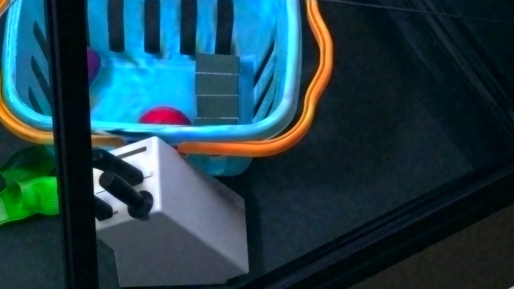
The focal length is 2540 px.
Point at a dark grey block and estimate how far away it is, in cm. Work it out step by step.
Location: (208, 111)
Edges: (196, 110), (238, 110)
Apparent size = 238 - 196 = 42 px
Real size ≈ 3.6 cm
Depth = focal length · real size / apparent size = 2540 · 3.6 / 42 = 217.7 cm
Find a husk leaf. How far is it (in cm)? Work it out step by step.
Location: (30, 163)
Edges: (15, 152), (30, 179)
Apparent size = √((30 - 15)² + (179 - 152)²) = 31 px
Real size ≈ 2.6 cm
Depth = focal length · real size / apparent size = 2540 · 2.6 / 31 = 213.0 cm
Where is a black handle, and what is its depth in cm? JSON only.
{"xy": [128, 193], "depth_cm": 199.1}
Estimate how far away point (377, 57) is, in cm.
224.8
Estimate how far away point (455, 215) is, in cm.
216.9
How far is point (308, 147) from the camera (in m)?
2.199
